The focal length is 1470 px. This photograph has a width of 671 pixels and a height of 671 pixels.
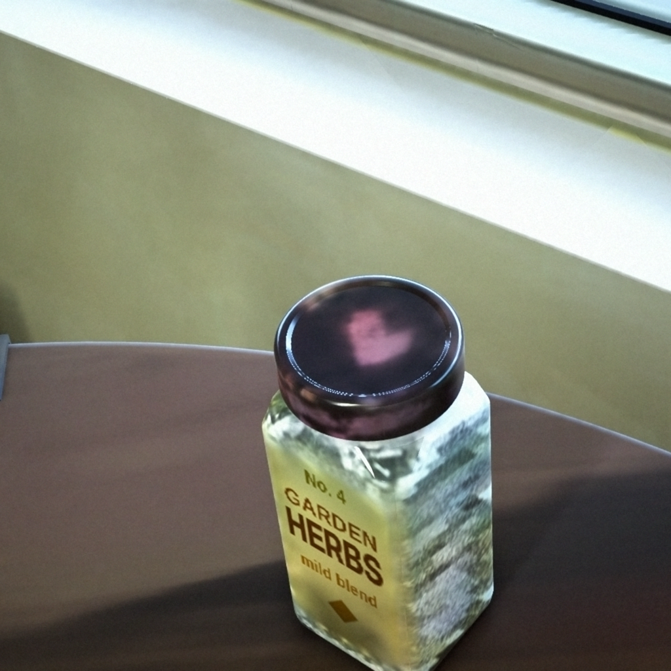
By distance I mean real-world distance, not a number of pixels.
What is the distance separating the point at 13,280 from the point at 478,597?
95.9cm

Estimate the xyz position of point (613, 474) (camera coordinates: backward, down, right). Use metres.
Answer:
(-0.430, 0.041, 0.081)

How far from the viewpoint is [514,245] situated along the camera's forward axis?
840 millimetres

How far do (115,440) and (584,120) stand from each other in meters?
0.52

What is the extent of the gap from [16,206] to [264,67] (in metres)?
0.32

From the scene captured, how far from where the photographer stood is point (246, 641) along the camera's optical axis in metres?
0.40

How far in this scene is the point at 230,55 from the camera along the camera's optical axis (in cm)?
98.7

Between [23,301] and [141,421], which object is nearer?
[141,421]

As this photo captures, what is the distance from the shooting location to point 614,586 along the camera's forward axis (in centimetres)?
40.2

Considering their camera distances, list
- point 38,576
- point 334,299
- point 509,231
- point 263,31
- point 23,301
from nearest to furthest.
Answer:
point 334,299
point 38,576
point 509,231
point 263,31
point 23,301

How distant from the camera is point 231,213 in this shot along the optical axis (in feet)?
3.29

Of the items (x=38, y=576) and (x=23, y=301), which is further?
(x=23, y=301)

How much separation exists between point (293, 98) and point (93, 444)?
525 millimetres

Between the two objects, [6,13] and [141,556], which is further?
[6,13]

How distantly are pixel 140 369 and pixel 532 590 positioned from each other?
15.1 cm

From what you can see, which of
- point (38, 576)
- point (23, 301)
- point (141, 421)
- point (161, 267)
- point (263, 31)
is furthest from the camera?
point (23, 301)

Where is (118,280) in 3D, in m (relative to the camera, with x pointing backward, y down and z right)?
(-1.165, -0.044, -0.171)

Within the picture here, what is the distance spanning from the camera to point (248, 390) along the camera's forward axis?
0.47 m

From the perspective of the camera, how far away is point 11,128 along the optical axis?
44.15 inches

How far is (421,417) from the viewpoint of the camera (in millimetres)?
321

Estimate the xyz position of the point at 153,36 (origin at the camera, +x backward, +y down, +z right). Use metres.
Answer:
(-1.014, -0.206, -0.126)

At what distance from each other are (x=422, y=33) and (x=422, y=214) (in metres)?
0.14

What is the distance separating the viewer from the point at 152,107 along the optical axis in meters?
0.98
